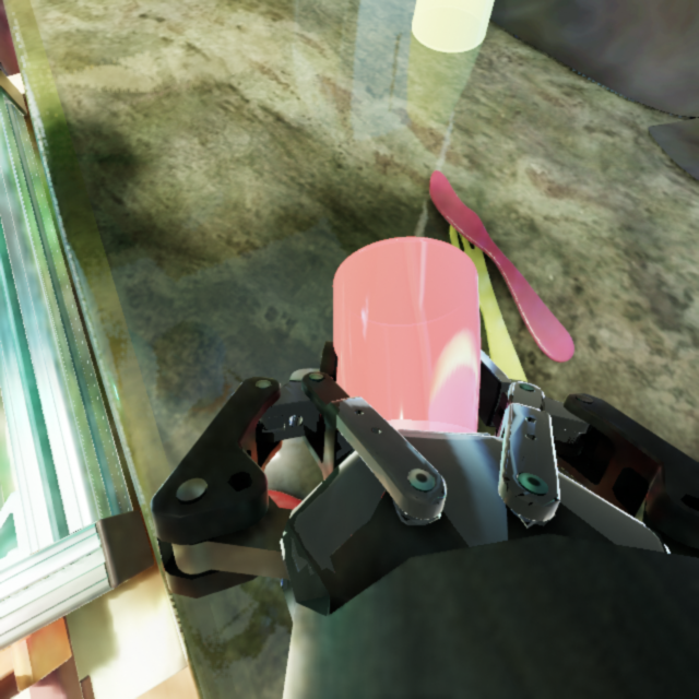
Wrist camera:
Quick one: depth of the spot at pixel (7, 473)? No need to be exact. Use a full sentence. The spot at pixel (7, 473) sits 23 cm from the camera.
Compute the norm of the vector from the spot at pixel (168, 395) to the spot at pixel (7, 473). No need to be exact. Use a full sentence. distance from the spot at pixel (168, 395) to the spot at pixel (7, 473) is roughly 15 cm
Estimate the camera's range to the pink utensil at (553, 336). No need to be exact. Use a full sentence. The camera sees the pink utensil at (553, 336) at a depth of 21 cm.
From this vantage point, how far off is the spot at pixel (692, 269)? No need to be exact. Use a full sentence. Relative to the camera, the spot at pixel (692, 269) sits at a depth of 24 cm.
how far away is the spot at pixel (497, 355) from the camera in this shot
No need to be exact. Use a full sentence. The spot at pixel (497, 355) appears at a camera distance of 21 cm.
